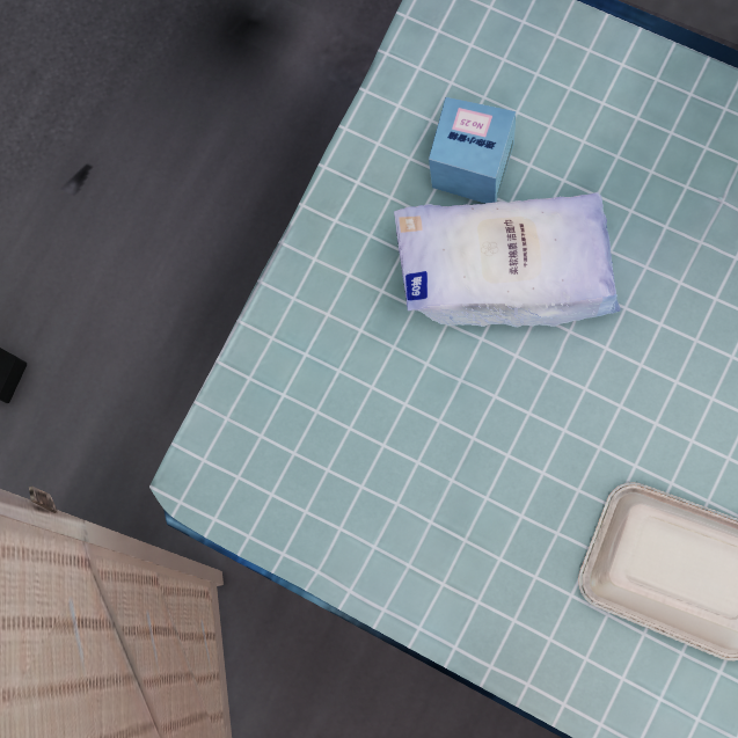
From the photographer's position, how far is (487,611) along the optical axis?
121.4 centimetres

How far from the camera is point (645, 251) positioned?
1.273m

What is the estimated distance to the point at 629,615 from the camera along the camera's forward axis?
118.8 centimetres

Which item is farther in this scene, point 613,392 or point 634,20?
point 634,20

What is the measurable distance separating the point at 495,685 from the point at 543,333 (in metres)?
0.355

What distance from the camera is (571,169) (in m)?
1.299

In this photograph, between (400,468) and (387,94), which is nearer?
(400,468)

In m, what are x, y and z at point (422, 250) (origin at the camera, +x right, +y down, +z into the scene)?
(0.052, -0.115, 1.195)

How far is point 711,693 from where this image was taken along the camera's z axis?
1.176 metres

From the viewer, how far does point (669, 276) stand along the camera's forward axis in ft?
4.148

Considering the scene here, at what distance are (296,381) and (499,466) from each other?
0.228 m

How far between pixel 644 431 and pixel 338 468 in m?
0.310

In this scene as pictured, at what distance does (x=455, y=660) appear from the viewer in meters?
1.207

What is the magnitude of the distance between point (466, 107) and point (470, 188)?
0.275ft

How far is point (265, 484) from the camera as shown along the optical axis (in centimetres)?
126.4

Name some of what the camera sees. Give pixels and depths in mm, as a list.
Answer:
- purple tissue pack [567, 262]: 1171 mm
- beige plastic food box [649, 540]: 1159 mm
- small blue box [466, 130]: 1234 mm

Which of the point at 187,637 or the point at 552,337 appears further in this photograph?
the point at 187,637

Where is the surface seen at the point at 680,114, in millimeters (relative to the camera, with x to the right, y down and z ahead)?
(328, -269, 1299)
